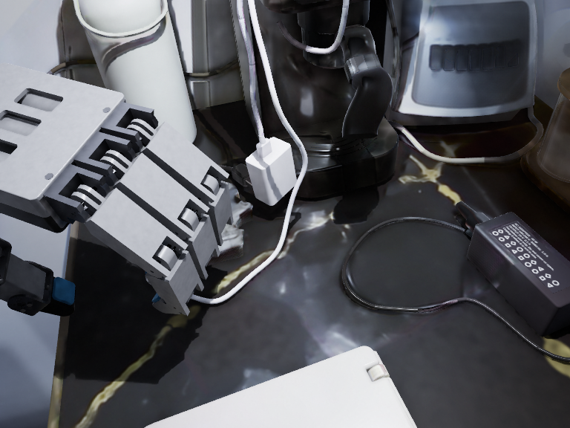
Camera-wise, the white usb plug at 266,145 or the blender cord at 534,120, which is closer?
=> The white usb plug.
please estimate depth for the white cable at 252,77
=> 405 millimeters.
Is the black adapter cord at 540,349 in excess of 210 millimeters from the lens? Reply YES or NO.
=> YES.
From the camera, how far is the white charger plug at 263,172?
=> 459 millimeters.
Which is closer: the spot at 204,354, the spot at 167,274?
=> The spot at 167,274.
